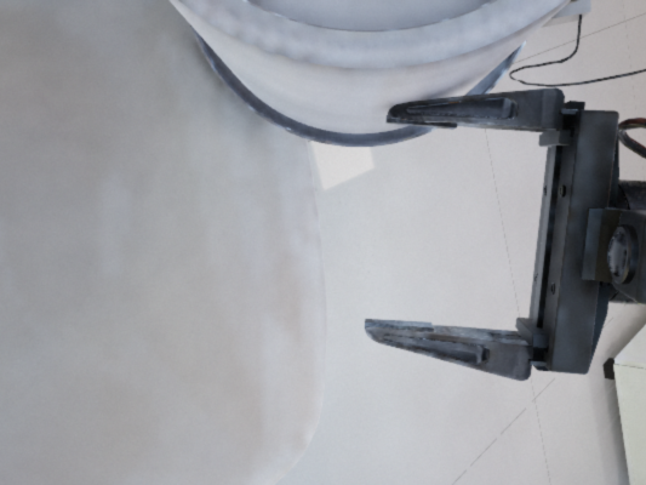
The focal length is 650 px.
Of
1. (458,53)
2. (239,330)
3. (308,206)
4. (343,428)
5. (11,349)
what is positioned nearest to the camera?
(458,53)

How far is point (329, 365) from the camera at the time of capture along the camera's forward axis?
44.86 inches

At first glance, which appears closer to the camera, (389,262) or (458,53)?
(458,53)

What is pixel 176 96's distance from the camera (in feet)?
1.367

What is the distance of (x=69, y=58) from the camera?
37.2cm

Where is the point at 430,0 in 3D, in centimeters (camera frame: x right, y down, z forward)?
(3.1, -7.1, 19.0)

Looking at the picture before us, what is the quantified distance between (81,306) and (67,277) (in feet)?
0.064

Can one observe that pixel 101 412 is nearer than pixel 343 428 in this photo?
Yes

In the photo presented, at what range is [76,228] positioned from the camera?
377 mm

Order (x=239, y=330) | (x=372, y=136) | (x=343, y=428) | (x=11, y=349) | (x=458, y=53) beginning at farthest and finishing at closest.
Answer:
(x=343, y=428) → (x=239, y=330) → (x=372, y=136) → (x=11, y=349) → (x=458, y=53)

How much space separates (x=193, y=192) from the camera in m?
0.427

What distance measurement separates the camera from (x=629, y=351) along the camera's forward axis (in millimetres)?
1848

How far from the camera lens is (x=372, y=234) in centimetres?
120.5

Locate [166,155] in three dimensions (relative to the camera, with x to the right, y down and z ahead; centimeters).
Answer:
(-10.0, -5.5, 41.3)

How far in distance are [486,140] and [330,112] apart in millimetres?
1203

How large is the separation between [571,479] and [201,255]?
5.459 feet

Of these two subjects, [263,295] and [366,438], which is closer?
[263,295]

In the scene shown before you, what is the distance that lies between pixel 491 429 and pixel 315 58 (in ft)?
4.744

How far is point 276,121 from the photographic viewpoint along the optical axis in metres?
0.429

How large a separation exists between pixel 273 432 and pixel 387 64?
14.05 inches

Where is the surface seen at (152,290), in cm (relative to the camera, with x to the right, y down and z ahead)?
(-10.8, 3.0, 41.0)

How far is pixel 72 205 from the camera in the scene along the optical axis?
0.375 meters

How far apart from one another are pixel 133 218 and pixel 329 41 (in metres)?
0.245
